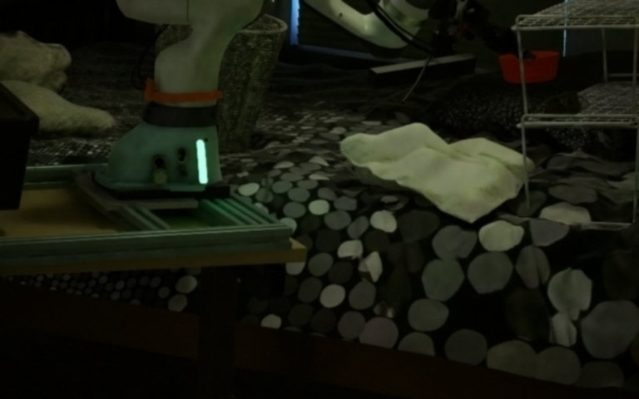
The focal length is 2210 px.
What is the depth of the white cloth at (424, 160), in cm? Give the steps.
Physical span ≈ 33.8 cm
Edge pixels: (353, 134), (517, 195)
Span in pixels = √((517 - 353)² + (195 - 134)²) = 175 px
Distance from the camera = focal length × physical span / span in pixels = 2210 × 33.8 / 175 = 426.8 cm
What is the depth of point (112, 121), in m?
4.624
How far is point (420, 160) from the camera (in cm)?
416.1
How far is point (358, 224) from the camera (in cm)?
412.7
